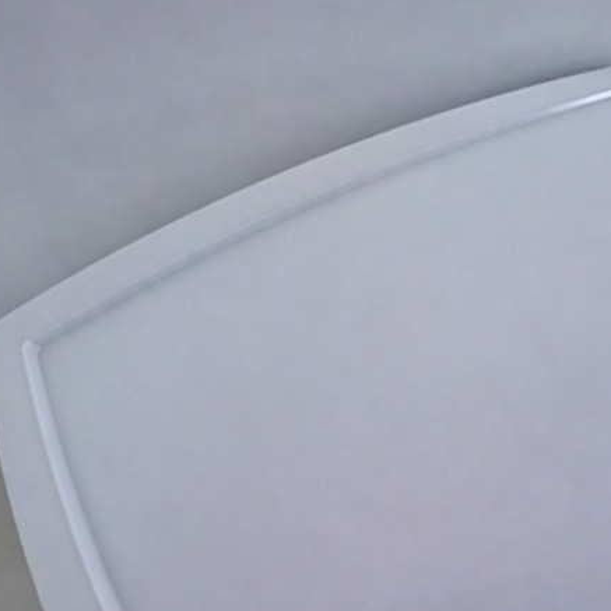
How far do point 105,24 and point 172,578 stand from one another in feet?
0.693

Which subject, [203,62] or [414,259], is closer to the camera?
[414,259]

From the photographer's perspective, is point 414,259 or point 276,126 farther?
point 276,126

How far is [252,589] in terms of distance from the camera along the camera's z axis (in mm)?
124

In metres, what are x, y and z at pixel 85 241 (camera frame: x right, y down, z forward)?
(-0.124, -0.038, 0.288)

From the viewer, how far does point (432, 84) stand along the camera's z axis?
263mm

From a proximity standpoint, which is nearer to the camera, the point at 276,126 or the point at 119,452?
the point at 119,452

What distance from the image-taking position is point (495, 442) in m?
0.139

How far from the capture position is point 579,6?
23.3 centimetres

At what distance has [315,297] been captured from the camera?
0.584 feet

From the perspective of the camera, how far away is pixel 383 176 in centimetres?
21.2

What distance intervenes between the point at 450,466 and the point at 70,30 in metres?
0.224

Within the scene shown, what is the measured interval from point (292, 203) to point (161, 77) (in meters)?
0.095

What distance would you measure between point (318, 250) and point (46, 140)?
151 millimetres

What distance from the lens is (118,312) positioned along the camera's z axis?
18.6 cm

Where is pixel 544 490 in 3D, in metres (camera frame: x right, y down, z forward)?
(0.063, 0.049, 0.128)

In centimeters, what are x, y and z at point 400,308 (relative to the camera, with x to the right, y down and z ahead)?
(3.0, 0.1, 17.1)

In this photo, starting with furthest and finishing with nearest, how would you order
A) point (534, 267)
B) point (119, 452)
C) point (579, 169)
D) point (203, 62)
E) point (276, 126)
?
point (276, 126) > point (203, 62) > point (579, 169) > point (534, 267) > point (119, 452)

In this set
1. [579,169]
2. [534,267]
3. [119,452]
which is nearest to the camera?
[119,452]

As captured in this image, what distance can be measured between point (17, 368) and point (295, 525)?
114mm

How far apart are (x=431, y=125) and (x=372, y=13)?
0.203 ft

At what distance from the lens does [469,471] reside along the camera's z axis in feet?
0.443

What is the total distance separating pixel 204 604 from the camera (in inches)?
4.82
